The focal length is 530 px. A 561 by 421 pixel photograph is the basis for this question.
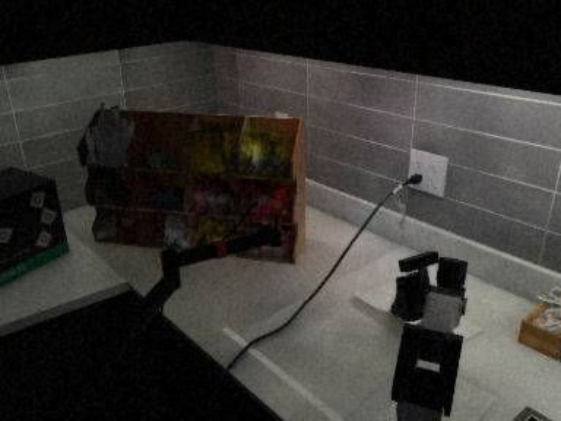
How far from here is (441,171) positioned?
1513mm

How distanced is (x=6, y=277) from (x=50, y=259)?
148mm

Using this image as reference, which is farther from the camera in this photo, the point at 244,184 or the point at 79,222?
the point at 79,222

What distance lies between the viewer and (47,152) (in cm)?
184.2

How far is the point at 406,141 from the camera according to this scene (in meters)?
1.58

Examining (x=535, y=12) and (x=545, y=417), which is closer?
(x=535, y=12)

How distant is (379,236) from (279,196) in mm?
380

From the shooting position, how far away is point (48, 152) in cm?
184.6

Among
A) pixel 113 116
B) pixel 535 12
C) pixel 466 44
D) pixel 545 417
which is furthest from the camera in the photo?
pixel 113 116

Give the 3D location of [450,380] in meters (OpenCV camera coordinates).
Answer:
(0.258, 0.259, 0.826)

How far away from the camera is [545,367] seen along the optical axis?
1.20 m

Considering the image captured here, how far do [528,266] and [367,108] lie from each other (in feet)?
2.08

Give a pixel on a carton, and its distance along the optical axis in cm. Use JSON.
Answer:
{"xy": [5, 234], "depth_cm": 146.9}

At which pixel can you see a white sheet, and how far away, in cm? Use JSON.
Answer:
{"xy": [371, 297], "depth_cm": 141.9}

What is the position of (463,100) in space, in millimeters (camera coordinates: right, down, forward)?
(470, -284, 1400)

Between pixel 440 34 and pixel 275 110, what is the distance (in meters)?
1.01

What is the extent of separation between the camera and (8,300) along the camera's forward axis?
143.5 cm

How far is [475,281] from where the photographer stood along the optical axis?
1.51 metres

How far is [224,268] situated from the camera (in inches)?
62.26
